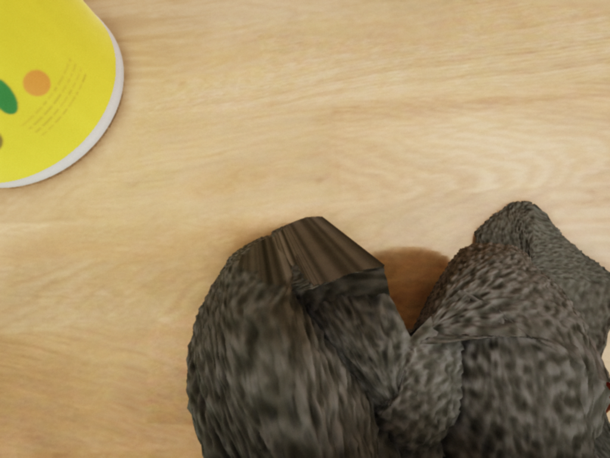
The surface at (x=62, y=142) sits 134 millimetres from the camera.
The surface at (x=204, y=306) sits 88 millimetres from the camera.
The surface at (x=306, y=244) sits 91 millimetres from the camera.
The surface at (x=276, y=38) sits 156 millimetres from the camera.
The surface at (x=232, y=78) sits 153 millimetres from the camera.
